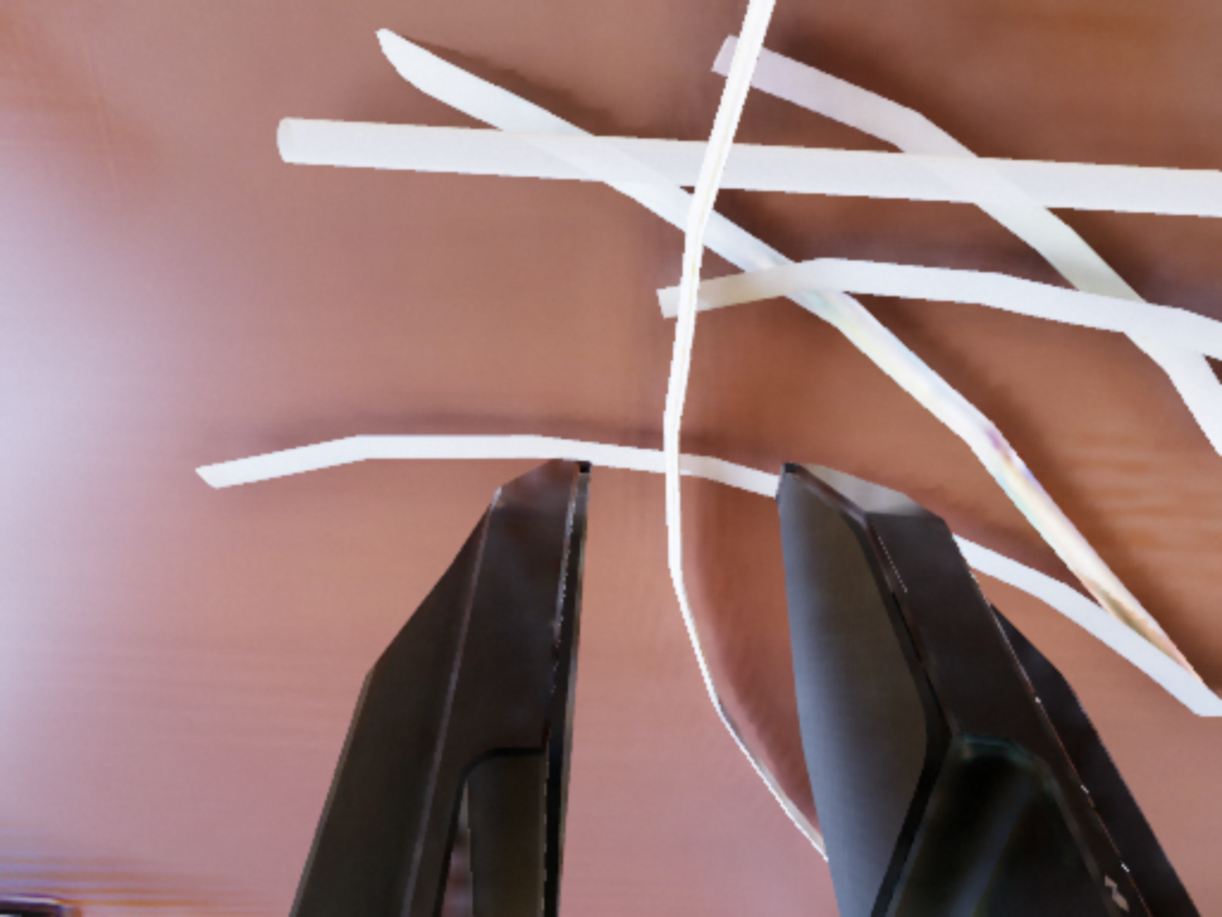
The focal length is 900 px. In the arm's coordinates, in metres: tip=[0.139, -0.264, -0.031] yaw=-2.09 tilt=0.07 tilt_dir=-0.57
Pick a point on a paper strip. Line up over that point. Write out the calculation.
Paper strip: pixel (760, 27)
Going straight down, the gripper lands at: (682, 387)
Offset right in the image ≈ 0.003 m
Offset up in the image ≈ 0.050 m
Image right, in the arm's axes = (cos(yaw), sin(yaw)) = (cos(-2.09), sin(-2.09)) = (-0.496, -0.868)
Image up, in the arm's axes = (-sin(yaw), cos(yaw)) = (0.868, -0.496)
Move = offset right × image right + offset up × image up = 0.003 × (-0.496, -0.868) + 0.050 × (0.868, -0.496) = (0.042, -0.027) m
New position = tip + move = (0.139, -0.264) + (0.042, -0.027) = (0.181, -0.291) m
Length of the move = √(0.042² + (-0.027)²) = 0.050 m
Lined up before moving (within 0.02 m)? 0.050 ≥ 0.02, so no
